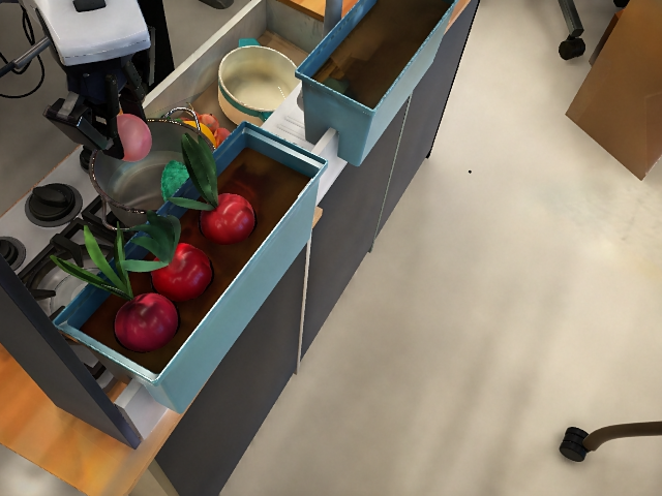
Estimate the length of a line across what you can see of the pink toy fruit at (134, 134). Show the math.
Real size: about 4.5 cm
Opposite edges: (131, 114), (138, 159)
Size in the image = sqrt((138 - 131)^2 + (159 - 114)^2) = 46 px
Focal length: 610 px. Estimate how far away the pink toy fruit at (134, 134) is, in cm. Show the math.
Depth = focal length * real size / size in the image = 610 * 4.5 / 46 = 59.7 cm
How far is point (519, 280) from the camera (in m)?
1.454
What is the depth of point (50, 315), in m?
0.608
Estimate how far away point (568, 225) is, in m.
1.568
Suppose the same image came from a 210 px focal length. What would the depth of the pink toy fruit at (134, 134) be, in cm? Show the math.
Depth = focal length * real size / size in the image = 210 * 4.5 / 46 = 20.5 cm
